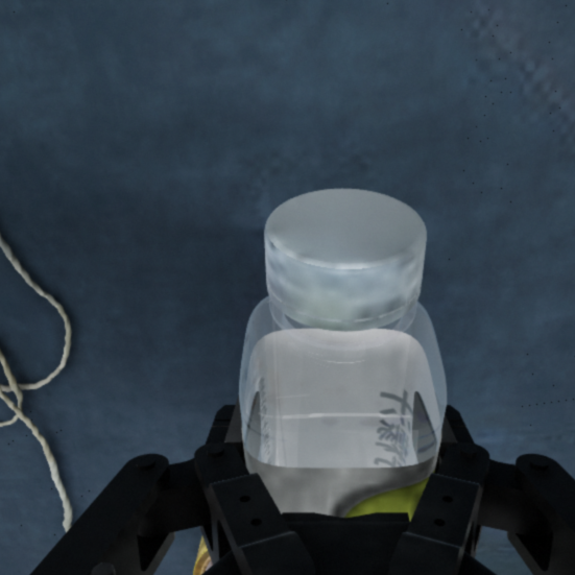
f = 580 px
(1) How far are pixel 96,408 and pixel 516,385 from each other (cm)? Digits only.
Solution: 26.2
(2) How far from the camera would you say pixel 424,558 is (cm)? Digits only.
Solution: 11.1
(3) How far into the scene is pixel 366,531, counting from the camera (cm)? Digits only.
Solution: 13.1
(4) Distance from camera: which is greater, pixel 96,480 or pixel 122,81?
Solution: pixel 96,480
